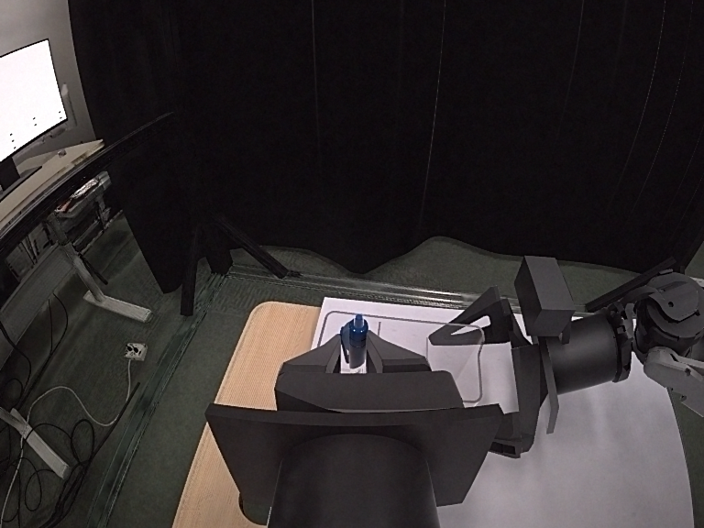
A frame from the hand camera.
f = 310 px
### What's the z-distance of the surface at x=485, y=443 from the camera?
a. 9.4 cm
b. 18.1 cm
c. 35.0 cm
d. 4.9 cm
a

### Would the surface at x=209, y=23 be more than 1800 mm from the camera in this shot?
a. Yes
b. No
b

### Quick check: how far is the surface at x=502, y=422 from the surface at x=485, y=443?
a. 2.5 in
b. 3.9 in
b

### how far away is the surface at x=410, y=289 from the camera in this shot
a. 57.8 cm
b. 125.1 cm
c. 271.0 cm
b

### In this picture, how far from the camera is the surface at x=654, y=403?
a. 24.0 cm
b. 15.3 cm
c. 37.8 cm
a

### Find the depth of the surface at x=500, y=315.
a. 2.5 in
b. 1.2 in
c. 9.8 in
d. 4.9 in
c

